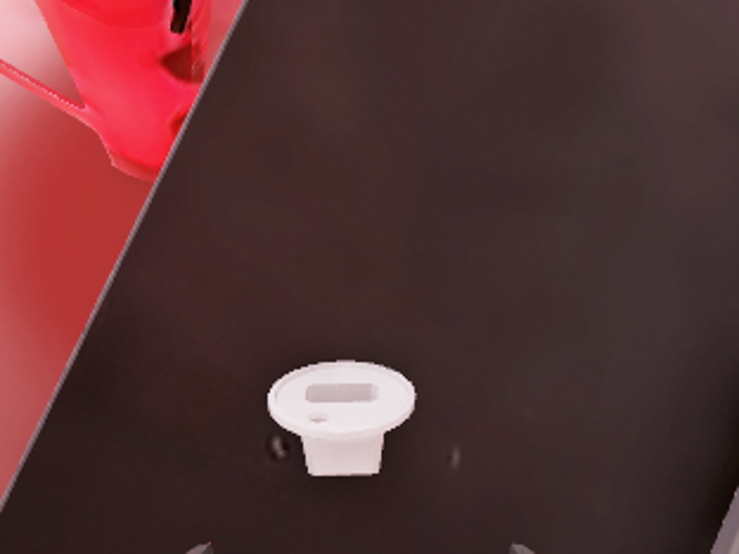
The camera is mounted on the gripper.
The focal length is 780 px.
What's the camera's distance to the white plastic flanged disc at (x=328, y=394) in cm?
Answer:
18.6
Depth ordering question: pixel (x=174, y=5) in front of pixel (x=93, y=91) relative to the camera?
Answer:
Yes.
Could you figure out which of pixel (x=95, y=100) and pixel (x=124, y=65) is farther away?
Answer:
pixel (x=95, y=100)
